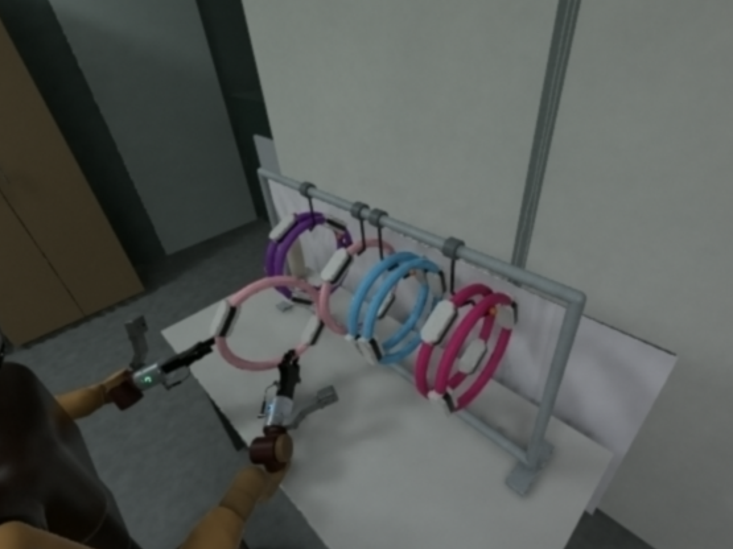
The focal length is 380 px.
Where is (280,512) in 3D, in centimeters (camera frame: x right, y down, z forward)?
(-32.9, 94.2, 153.5)

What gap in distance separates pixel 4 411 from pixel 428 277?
790 mm

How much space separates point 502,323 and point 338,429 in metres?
0.497

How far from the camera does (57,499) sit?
0.533m

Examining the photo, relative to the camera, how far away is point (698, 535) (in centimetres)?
110.9

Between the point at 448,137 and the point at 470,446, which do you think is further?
the point at 448,137

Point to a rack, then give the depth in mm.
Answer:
(449, 247), 705 mm

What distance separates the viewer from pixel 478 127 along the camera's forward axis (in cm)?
106.7

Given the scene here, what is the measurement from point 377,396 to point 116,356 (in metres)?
1.995

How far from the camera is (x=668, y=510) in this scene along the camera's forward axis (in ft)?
3.768

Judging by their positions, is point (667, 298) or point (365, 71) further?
point (365, 71)

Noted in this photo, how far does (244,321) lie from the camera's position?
4.566 feet

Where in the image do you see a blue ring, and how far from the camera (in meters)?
[440, 281], 0.958 meters

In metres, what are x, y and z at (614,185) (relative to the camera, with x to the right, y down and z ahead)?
(0.588, -0.210, 0.865)

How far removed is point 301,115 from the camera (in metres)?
1.681

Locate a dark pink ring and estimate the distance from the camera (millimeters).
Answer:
(441, 389), 722 millimeters

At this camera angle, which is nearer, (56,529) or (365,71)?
(56,529)

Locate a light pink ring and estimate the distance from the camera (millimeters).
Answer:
[223,323], 901 millimeters

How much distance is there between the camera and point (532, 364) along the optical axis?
3.322ft

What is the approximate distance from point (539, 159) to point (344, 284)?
0.910 meters

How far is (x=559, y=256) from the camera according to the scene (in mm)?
1053
